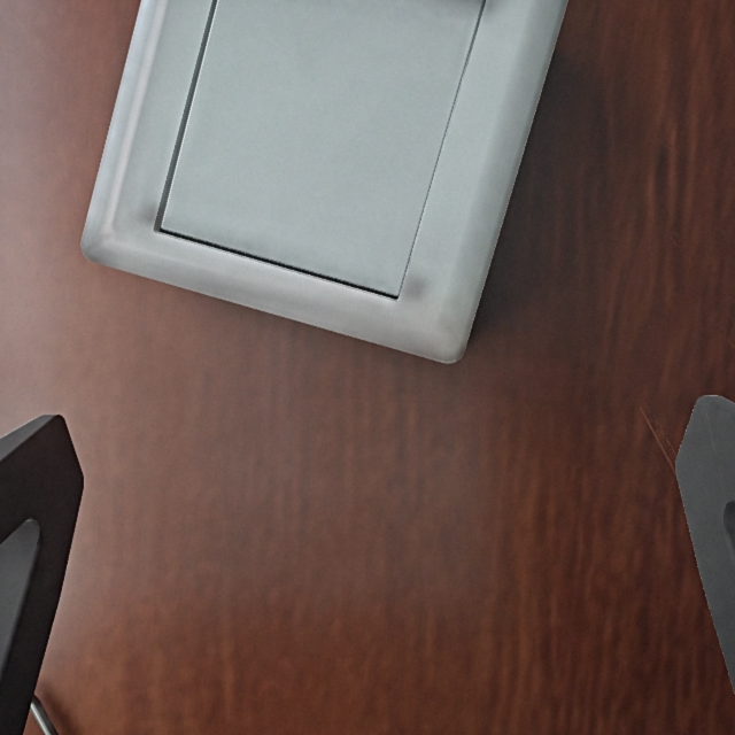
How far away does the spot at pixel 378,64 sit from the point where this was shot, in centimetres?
15 centimeters
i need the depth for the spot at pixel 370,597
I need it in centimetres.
20 centimeters
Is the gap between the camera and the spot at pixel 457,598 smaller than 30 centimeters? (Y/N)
Y
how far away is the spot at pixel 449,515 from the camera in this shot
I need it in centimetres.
20 centimeters
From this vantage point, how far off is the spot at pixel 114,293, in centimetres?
20 centimeters
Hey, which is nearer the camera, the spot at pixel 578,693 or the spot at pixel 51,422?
the spot at pixel 51,422
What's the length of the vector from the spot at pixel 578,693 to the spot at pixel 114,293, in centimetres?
17 centimeters
